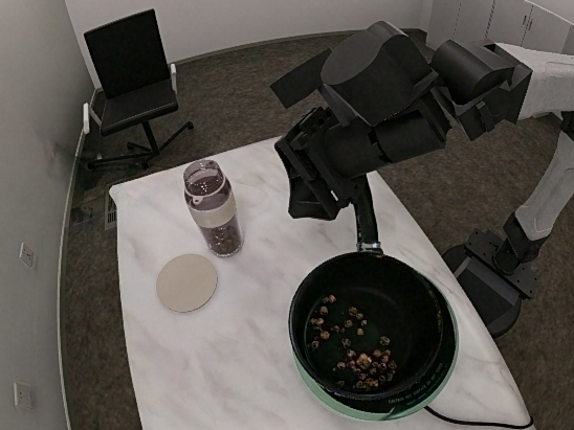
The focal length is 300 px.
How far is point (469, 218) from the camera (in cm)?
152.3
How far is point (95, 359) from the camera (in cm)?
106.9
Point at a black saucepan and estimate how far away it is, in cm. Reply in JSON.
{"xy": [370, 275], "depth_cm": 42.9}
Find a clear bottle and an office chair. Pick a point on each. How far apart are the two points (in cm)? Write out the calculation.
Clear bottle: at (214, 199), depth ~ 45.8 cm
Office chair: at (123, 82), depth ~ 152.9 cm
Offset across the image ~ 120.8 cm
Depth offset = 152.9 - 45.8 = 107.1 cm
Straight-line distance = sqrt(offset across the image**2 + depth offset**2) = sqrt(120.8**2 + 107.1**2) = 161.4 cm
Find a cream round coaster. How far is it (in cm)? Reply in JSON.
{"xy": [175, 279], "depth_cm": 54.7}
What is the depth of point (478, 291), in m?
0.551
